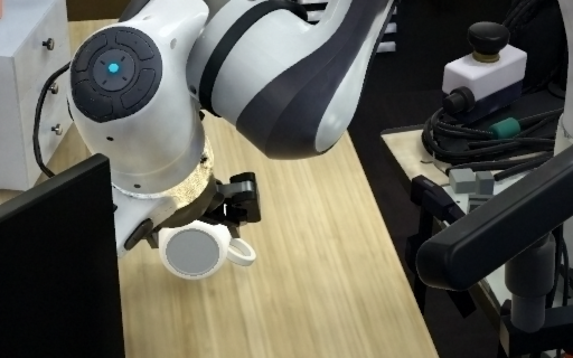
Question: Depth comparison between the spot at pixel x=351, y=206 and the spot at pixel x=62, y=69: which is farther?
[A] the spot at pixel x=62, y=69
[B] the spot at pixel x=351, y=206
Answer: B

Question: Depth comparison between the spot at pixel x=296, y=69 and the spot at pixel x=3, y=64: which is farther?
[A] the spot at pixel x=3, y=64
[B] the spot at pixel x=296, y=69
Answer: A

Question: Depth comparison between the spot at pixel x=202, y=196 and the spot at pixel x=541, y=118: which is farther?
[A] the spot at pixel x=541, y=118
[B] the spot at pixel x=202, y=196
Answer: A

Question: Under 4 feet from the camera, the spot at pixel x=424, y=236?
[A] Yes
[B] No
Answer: B

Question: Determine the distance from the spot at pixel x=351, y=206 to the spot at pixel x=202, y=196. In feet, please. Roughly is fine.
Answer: 1 foot

